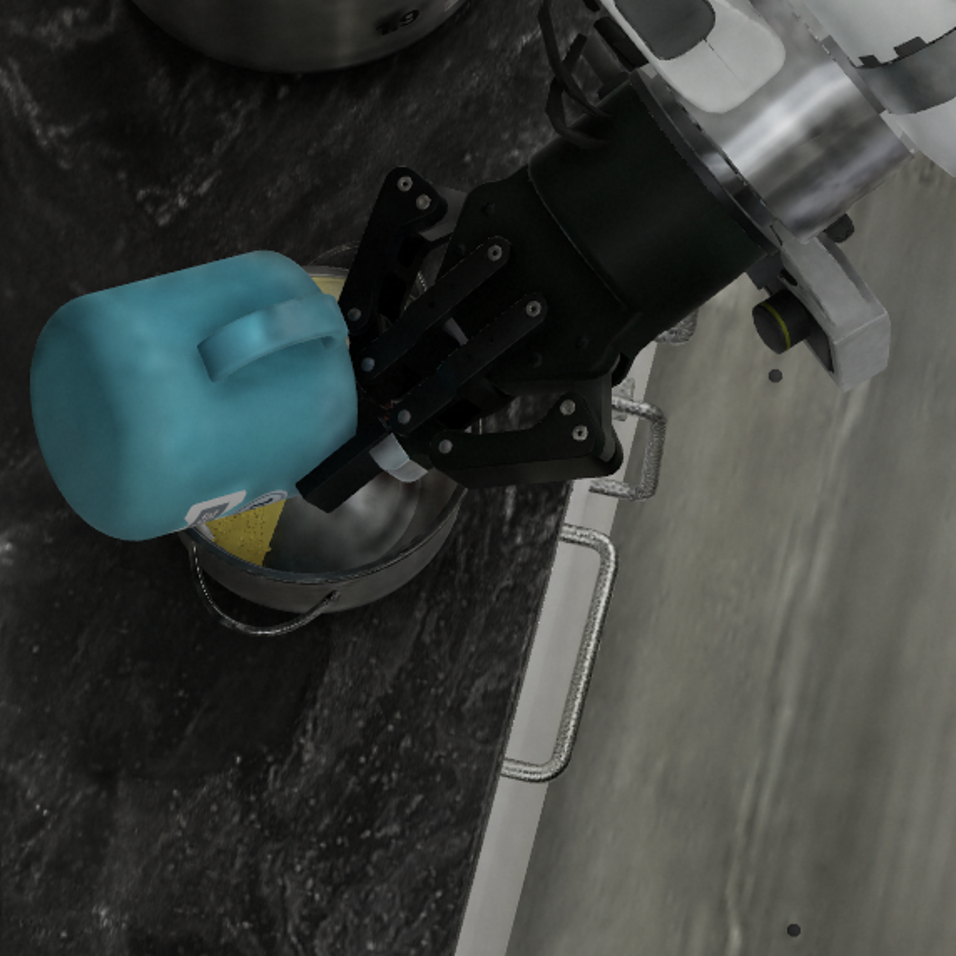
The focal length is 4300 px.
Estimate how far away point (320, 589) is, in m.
1.52
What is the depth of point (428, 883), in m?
1.52
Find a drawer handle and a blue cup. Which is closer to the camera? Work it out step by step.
Drawer handle: pixel (604, 589), depth ≈ 169.1 cm
Blue cup: pixel (256, 408), depth ≈ 141.9 cm
Comparison: 141.9 < 169.1
Closer: blue cup
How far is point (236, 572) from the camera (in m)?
1.52
